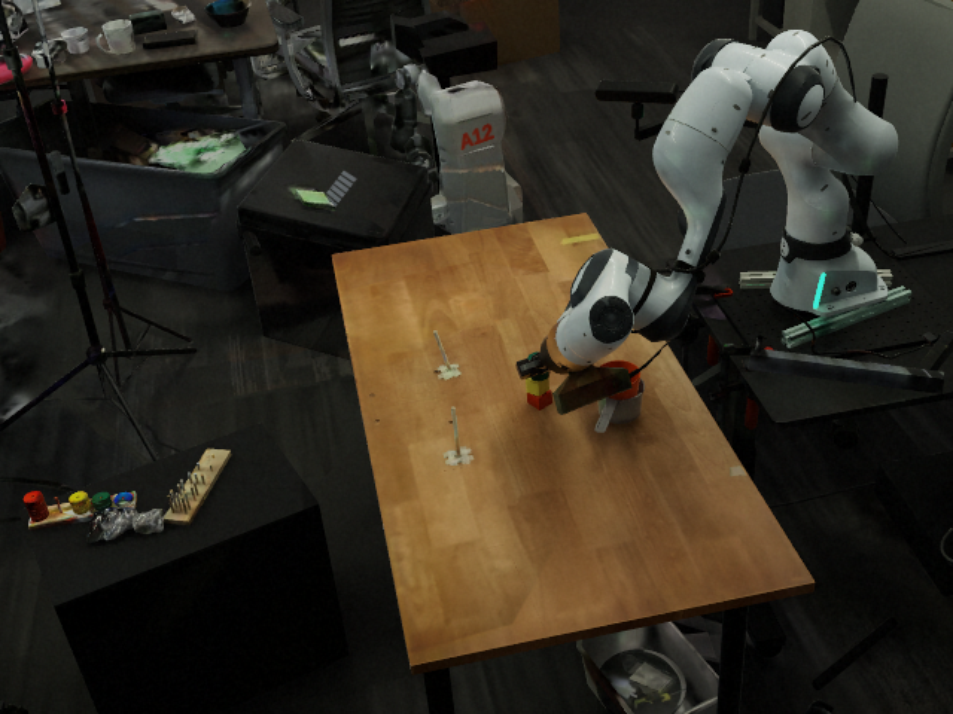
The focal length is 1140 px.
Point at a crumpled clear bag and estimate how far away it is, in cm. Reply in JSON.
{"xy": [116, 524], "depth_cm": 220.8}
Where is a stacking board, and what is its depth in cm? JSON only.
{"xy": [64, 513], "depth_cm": 226.5}
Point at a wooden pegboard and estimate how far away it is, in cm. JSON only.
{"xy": [203, 472], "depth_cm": 234.0}
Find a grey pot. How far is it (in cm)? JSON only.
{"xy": [609, 409], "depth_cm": 194.8}
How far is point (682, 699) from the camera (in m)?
2.289
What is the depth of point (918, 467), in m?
2.763
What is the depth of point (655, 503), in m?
1.836
